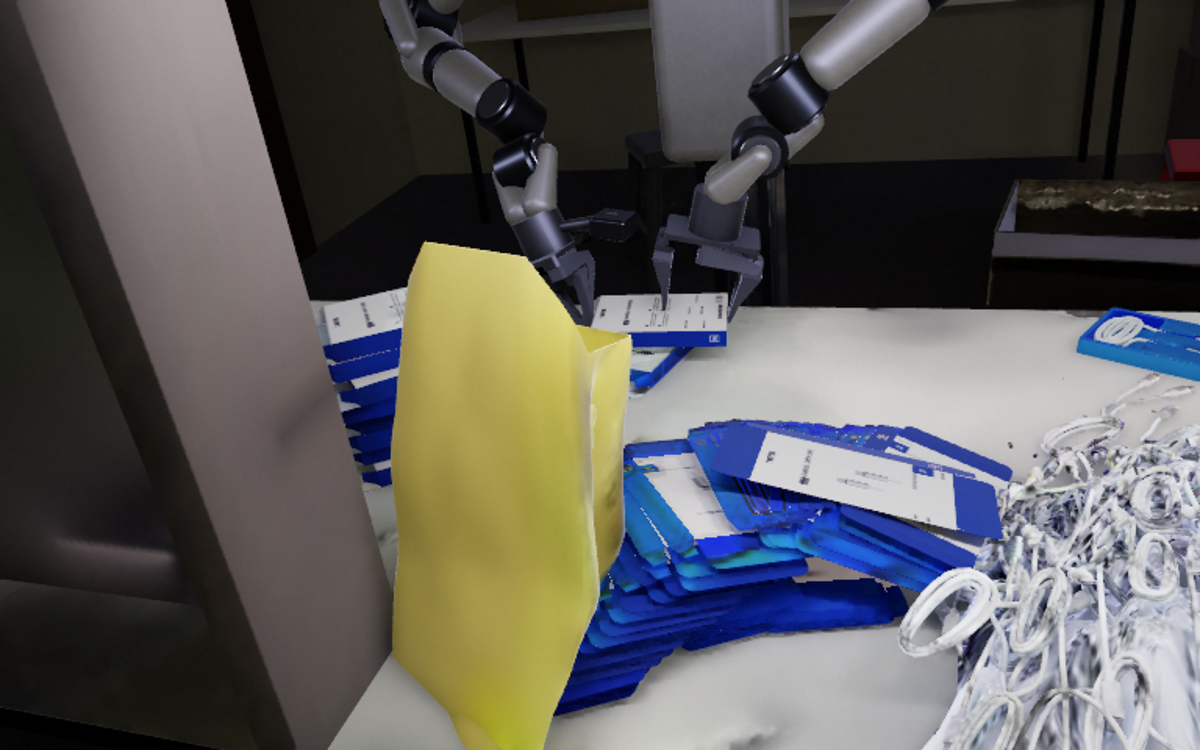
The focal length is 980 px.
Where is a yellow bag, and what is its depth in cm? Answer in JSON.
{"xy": [514, 374], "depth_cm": 60.0}
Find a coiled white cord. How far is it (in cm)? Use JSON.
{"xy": [1119, 338], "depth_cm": 102.0}
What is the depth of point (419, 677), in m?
0.717
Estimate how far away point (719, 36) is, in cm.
122.9
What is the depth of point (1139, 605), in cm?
61.7
